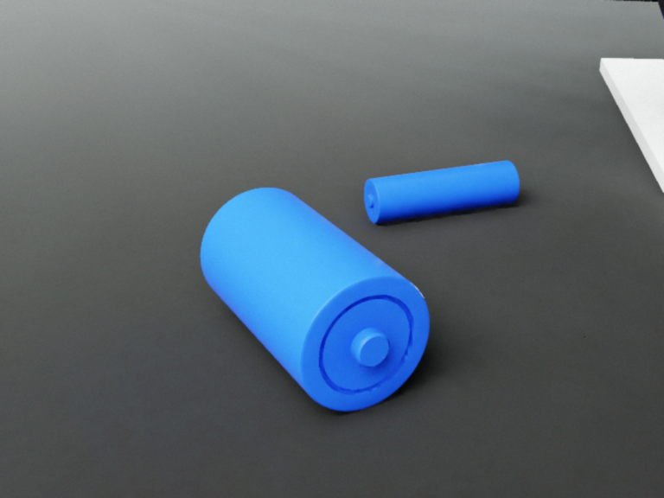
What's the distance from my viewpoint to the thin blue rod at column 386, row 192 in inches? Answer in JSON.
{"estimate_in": 11.6}

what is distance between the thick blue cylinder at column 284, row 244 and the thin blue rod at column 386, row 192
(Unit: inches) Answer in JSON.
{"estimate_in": 3.4}

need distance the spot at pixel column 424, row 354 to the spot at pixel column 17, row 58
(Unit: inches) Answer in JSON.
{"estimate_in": 13.8}

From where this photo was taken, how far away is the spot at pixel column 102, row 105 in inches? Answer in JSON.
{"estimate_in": 16.6}

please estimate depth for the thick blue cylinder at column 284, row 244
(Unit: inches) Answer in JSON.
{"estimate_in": 8.5}

